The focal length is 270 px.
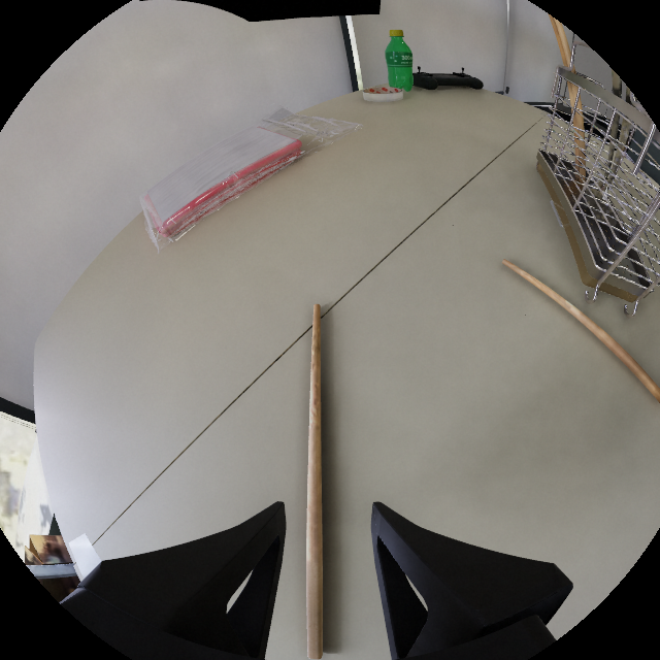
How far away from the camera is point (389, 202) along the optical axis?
222mm

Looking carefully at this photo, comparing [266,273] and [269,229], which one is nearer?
[266,273]

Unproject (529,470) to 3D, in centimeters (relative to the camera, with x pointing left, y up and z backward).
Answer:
(-11.6, -8.2, -10.8)

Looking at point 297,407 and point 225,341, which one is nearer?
point 297,407

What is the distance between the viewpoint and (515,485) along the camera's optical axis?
10.7 cm

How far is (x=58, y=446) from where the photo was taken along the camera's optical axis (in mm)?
168

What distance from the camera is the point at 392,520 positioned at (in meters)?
0.06

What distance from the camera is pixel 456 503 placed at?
111 mm

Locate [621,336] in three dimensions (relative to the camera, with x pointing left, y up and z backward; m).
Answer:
(-0.240, -0.006, -0.122)

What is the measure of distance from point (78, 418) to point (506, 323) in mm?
397

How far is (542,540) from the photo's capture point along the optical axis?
0.08 metres

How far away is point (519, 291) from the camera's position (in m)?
0.16

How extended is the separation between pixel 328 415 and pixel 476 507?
0.340ft

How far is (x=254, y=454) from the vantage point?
0.472 feet

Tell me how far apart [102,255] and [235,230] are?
11.32 inches

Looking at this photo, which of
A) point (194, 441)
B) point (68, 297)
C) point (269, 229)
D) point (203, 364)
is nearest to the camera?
point (194, 441)

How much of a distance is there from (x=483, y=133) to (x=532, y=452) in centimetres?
42.5

